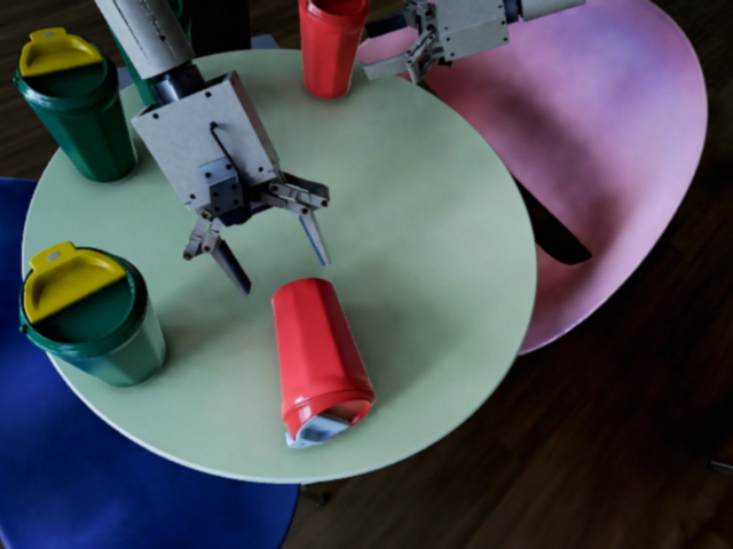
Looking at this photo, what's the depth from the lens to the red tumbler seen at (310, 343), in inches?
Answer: The depth is 17.8 in.
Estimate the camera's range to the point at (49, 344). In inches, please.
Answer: 14.4 in or so.
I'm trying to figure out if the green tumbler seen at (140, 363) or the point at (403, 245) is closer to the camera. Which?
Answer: That would be the green tumbler seen at (140, 363).
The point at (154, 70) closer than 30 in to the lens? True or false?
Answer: true
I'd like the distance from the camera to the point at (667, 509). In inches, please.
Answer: Close to 46.3 in.
